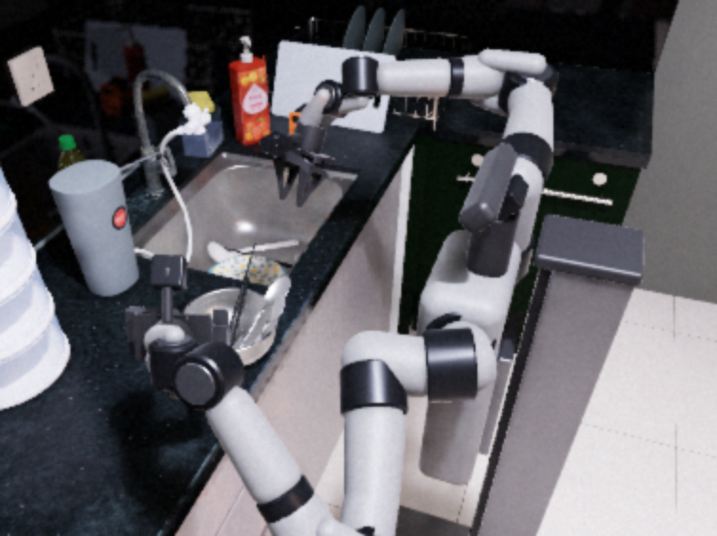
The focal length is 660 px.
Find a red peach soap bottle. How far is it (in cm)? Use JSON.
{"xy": [248, 124], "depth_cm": 183.5}
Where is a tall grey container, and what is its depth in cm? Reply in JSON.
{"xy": [107, 236], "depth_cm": 128.1}
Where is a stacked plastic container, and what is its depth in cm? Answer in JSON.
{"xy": [25, 373], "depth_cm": 113.5}
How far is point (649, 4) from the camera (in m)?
2.090
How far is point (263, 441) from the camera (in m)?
0.700
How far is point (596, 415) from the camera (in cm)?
223.9
